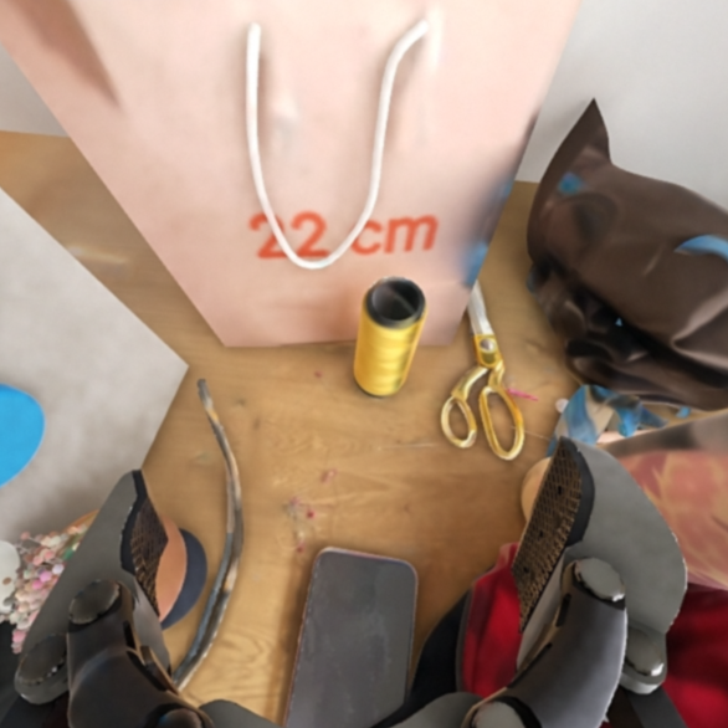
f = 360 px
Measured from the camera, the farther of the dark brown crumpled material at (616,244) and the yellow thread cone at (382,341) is the dark brown crumpled material.
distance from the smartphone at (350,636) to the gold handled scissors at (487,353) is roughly 10.1 inches
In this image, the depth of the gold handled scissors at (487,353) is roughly 13.6 inches.
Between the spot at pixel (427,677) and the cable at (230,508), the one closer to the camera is the spot at pixel (427,677).
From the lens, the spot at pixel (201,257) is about 9.5 inches away.
